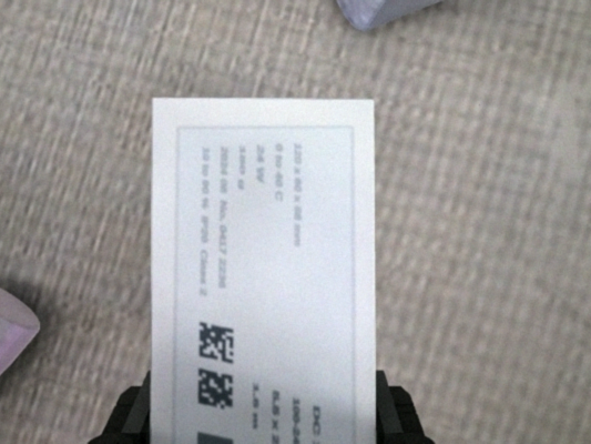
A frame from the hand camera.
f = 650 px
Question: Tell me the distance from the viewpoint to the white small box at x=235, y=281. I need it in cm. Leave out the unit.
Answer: 17.5

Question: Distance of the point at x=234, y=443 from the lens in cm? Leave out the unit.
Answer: 17.1

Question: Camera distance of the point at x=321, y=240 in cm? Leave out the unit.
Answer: 17.6

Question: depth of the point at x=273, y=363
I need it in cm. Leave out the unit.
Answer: 17.3

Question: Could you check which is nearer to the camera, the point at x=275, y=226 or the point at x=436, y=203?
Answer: point at x=275, y=226

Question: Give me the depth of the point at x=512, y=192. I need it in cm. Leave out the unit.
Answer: 34.9

